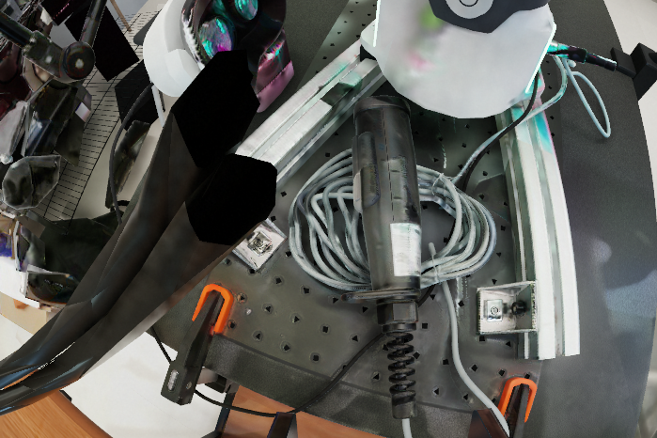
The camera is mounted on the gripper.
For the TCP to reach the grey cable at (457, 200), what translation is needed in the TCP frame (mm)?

Estimate: 67 millimetres right, 91 millimetres up and 140 millimetres forward.

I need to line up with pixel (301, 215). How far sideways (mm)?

Estimate: 63 millimetres left.

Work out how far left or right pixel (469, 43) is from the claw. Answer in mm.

Roughly 65 millimetres right.

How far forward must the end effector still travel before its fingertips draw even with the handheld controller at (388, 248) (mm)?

The handheld controller: 109 millimetres.

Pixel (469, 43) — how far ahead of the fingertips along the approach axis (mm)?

Around 88 millimetres to go.

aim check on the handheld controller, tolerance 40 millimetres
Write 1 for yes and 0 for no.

0

